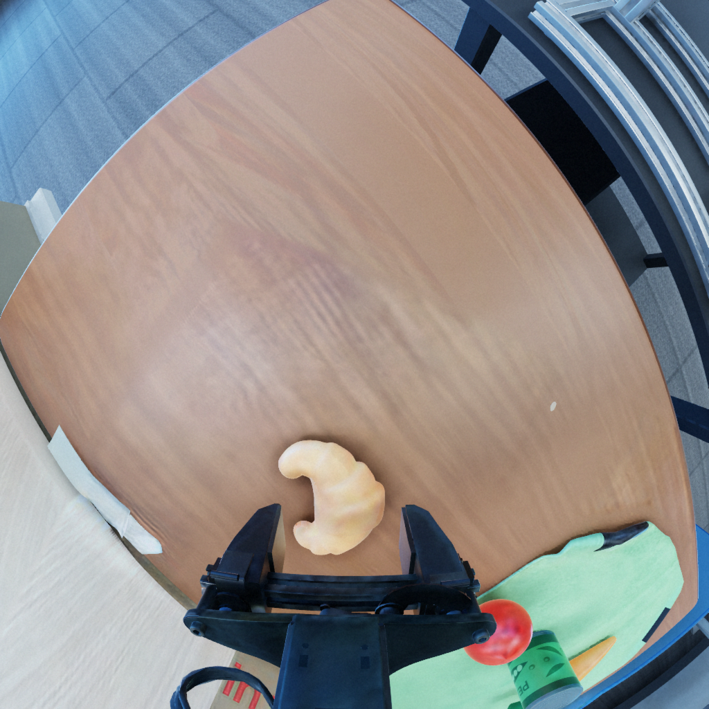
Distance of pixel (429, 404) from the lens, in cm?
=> 16.2 centimetres
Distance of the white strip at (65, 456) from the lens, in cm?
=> 17.0 centimetres
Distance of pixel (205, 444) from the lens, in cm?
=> 16.8 centimetres
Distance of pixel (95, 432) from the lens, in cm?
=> 17.0 centimetres
